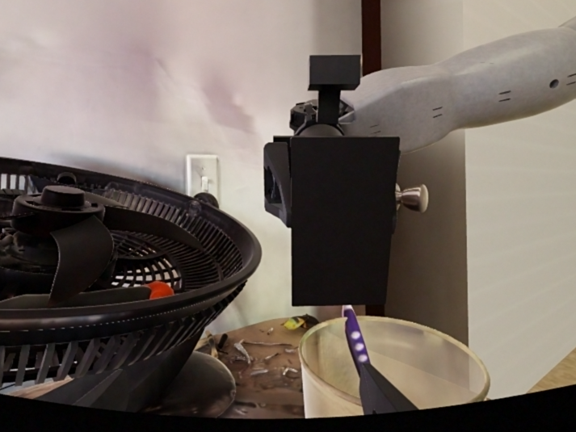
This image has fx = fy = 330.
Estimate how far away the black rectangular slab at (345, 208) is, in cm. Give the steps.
Physical size: about 12.2 cm
Edges: (345, 136), (345, 305)
Apparent size = 305 - 136 = 169 px
Distance from the camera = focal length * physical size / apparent size = 330 * 12.2 / 169 = 23.8 cm
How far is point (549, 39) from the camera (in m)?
0.372
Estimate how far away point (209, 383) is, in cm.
44.7
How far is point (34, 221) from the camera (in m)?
0.324
